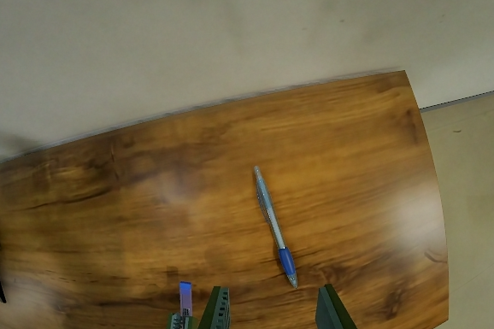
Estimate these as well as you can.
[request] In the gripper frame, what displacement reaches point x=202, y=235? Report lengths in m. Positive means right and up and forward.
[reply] -0.063, -0.019, 0.133
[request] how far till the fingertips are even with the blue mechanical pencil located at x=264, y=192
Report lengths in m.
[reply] 0.131
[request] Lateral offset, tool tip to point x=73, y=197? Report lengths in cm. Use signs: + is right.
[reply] -23.5
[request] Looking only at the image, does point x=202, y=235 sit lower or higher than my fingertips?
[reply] higher
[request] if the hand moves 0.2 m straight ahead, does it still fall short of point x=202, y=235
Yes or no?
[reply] no
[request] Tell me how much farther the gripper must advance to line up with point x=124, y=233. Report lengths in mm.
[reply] 133
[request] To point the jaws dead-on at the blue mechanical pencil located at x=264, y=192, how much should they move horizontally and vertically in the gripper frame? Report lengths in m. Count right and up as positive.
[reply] -0.001, 0.028
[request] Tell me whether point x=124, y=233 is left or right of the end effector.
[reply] left
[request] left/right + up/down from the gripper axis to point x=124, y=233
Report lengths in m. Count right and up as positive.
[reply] -0.156, -0.027
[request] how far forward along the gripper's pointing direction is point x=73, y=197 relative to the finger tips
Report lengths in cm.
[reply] 14.1
